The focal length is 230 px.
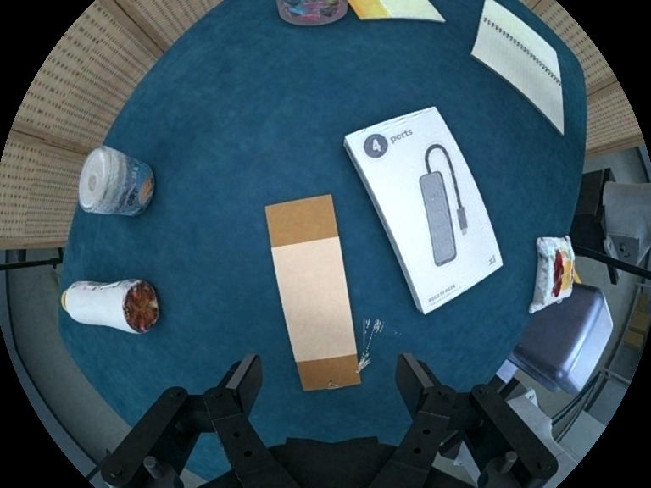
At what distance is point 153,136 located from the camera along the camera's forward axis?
0.739ft

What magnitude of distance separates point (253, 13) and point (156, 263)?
392mm

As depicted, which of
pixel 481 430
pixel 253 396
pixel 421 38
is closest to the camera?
pixel 481 430

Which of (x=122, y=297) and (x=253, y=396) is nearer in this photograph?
(x=253, y=396)

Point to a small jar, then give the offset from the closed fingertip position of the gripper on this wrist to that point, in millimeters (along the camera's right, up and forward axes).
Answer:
(138,170), offset (-214, 156, 68)

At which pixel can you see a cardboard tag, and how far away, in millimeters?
[317, 308], 229 millimeters

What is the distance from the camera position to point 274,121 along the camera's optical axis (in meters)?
0.223

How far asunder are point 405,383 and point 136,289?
0.268m

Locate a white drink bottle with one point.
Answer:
[130,307]

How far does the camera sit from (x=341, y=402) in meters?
0.236

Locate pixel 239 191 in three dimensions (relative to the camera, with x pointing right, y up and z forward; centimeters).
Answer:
(-9.0, 5.6, 22.7)

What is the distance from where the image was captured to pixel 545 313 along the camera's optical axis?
324 millimetres

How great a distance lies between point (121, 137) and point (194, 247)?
0.231 metres

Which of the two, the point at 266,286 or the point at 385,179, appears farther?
the point at 266,286

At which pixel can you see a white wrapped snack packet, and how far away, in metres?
(555, 289), 0.199 metres

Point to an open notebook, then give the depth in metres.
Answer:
(497, 50), 0.205 metres

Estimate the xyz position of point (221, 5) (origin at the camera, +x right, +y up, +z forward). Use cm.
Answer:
(-17.8, 41.0, 21.3)

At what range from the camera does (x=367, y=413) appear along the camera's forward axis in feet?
0.776

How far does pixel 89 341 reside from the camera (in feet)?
0.793

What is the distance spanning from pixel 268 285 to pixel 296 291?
30 millimetres

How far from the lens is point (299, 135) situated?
0.224 m

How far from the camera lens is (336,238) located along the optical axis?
0.225 metres
